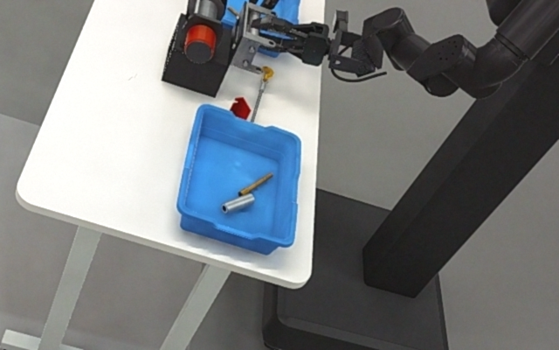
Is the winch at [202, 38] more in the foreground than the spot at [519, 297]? Yes.
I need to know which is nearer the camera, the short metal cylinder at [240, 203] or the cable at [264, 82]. The short metal cylinder, I think.
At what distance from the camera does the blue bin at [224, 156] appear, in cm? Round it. Around 171 cm.
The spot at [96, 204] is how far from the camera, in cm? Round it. About 150 cm from the camera.
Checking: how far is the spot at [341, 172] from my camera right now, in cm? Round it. Approximately 299 cm.
